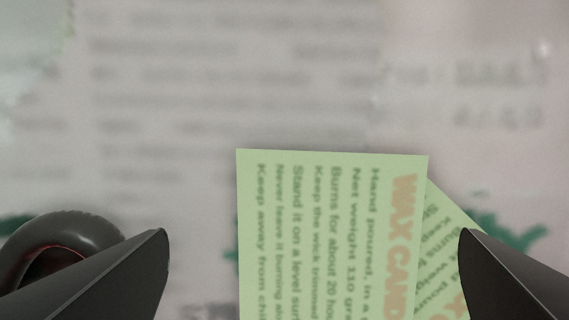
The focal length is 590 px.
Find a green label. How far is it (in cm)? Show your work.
Position in the image: (347, 262)
Edges: (238, 254), (418, 261)
Span in pixels = sqrt((418 - 238)**2 + (261 - 254)**2) = 180 px
Actual span ~ 3.2 cm
Depth = focal length * actual span / span in pixels = 590 * 3.2 / 180 = 10.5 cm
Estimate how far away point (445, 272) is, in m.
0.109
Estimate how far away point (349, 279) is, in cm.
10.7
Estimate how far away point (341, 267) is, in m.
0.106
